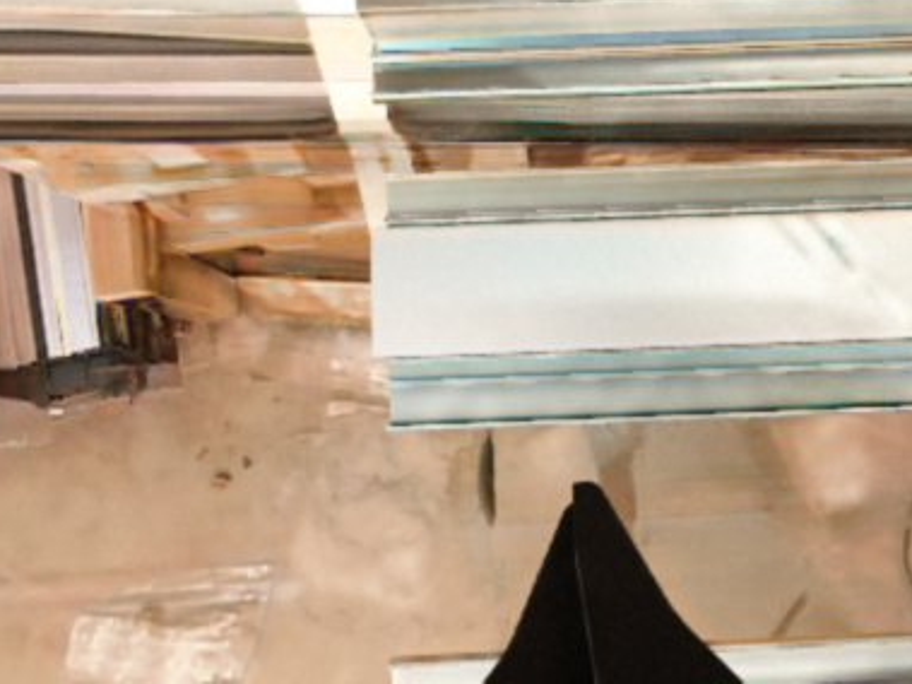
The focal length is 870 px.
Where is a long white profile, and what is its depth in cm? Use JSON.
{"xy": [523, 323], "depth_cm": 26.5}
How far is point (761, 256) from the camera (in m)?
0.268
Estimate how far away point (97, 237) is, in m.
0.895
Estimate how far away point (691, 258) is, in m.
0.268
